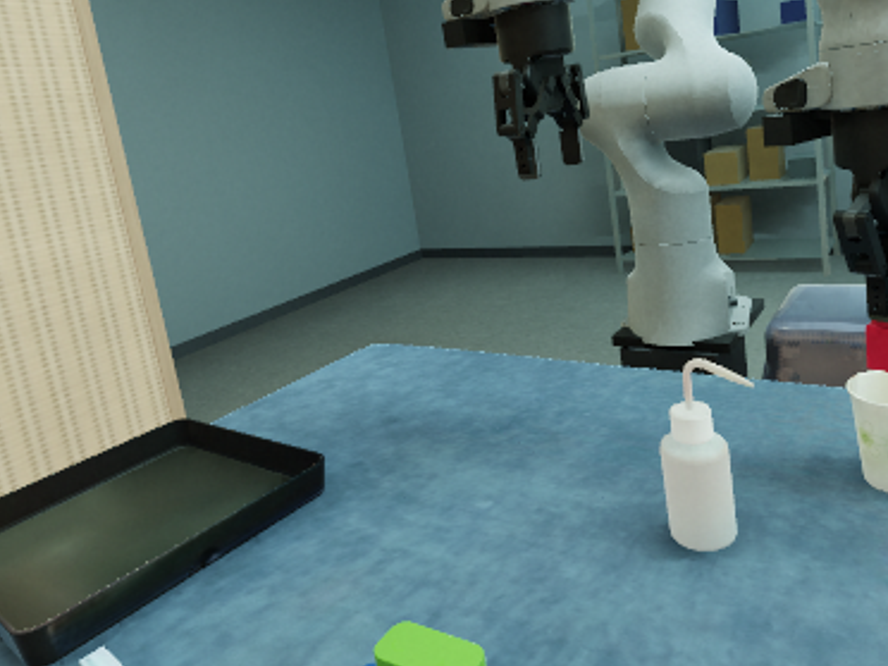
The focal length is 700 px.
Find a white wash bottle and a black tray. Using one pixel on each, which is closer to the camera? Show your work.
White wash bottle: pixel (700, 471), depth: about 54.0 cm
Black tray: pixel (51, 588), depth: about 62.9 cm
Depths: 54.0 < 62.9
Answer: white wash bottle
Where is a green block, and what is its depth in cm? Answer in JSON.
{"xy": [426, 655], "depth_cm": 36.2}
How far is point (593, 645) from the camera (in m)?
0.476
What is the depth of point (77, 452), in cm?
133.4
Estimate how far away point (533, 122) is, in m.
0.667
